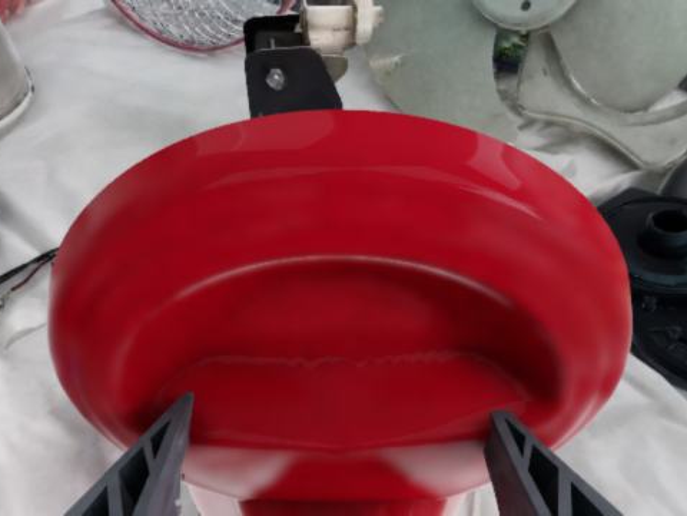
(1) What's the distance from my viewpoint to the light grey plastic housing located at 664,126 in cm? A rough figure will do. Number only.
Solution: 56
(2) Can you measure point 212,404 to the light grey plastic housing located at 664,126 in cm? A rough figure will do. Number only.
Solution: 59
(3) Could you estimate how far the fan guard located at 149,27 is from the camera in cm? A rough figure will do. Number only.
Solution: 73
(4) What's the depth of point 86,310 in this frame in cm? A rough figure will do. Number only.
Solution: 9
